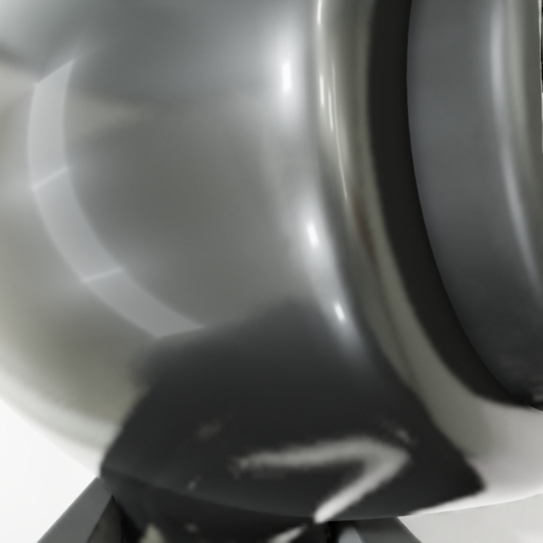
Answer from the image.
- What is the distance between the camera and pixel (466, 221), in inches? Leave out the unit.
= 1.3
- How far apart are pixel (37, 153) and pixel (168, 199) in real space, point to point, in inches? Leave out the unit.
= 0.6
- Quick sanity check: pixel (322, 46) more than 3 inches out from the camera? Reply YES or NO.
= NO
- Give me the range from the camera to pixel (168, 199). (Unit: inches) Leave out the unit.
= 1.5
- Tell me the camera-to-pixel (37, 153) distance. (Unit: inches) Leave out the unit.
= 1.7
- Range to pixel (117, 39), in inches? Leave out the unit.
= 1.6
